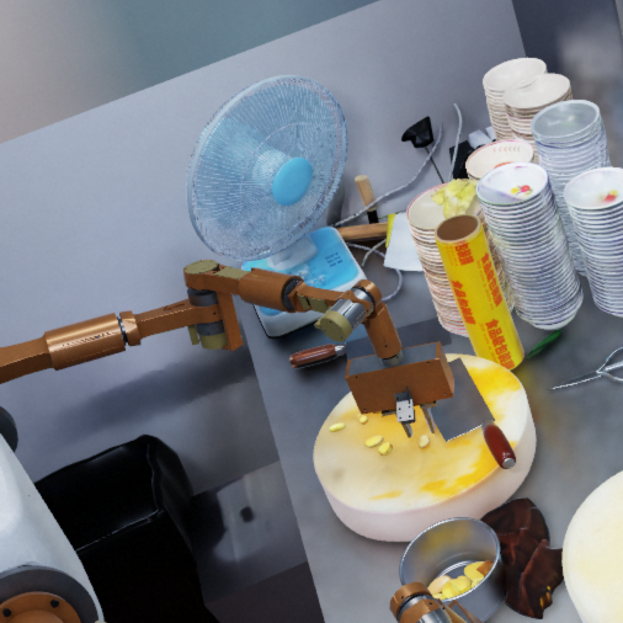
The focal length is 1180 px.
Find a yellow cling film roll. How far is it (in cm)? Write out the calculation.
Pixel: (473, 289)
Edges: (455, 302), (500, 287)
Size in the image = √((500 - 455)² + (302 - 287)²) = 47 px
Physical size ≈ 8.5 cm
Distance from the camera = focal length × physical size / size in the image = 1180 × 8.5 / 47 = 213.4 cm
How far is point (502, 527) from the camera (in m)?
1.855
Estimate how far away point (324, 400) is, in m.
2.260
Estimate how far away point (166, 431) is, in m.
2.844
